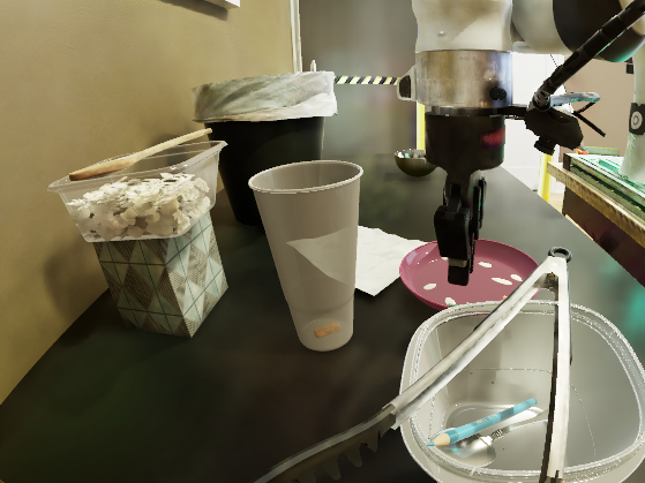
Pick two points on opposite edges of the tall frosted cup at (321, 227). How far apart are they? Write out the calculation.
True span: about 16.8 cm
Edges: (300, 162), (353, 324)
Span in the image = sqrt((353 - 300)^2 + (324 - 162)^2) = 170 px
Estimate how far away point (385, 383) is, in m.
0.31
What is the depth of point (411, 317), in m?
0.40
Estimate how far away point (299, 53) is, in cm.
176.2
